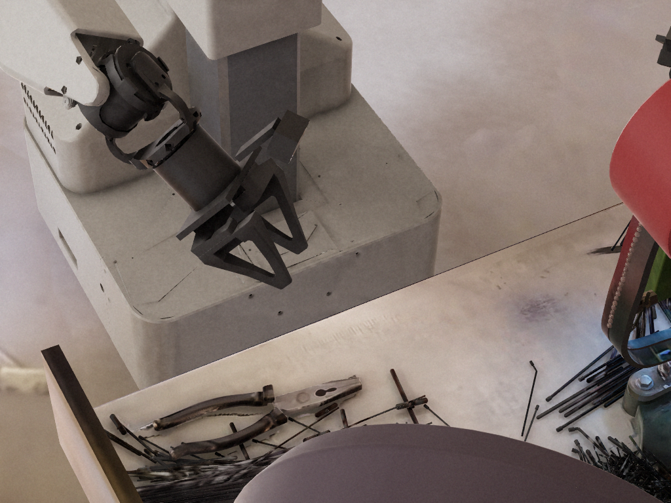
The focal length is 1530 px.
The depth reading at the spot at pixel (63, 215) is 231 cm.
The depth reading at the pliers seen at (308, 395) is 139 cm.
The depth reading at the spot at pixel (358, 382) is 141 cm.
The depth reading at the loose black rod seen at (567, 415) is 140 cm.
